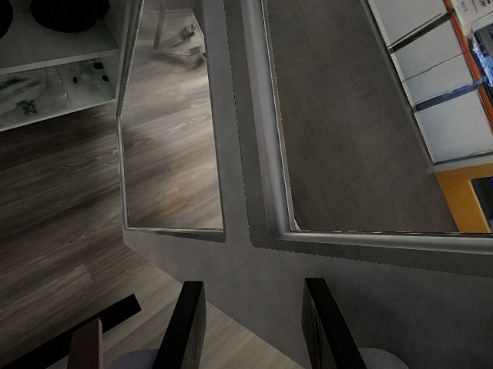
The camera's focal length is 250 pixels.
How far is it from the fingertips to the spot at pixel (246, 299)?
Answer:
Approximately 72 millimeters.
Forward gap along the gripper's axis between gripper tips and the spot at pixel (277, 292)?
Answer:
Looks like 32 millimeters.
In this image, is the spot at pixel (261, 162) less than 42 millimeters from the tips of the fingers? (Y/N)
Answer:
N.
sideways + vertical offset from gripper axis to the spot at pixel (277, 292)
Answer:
To center the spot at pixel (277, 292) on the tool axis, the gripper moves 14 millimeters to the right and 21 millimeters down.
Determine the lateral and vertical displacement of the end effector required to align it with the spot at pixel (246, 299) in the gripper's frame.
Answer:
Move 3 millimeters to the left and 45 millimeters down.
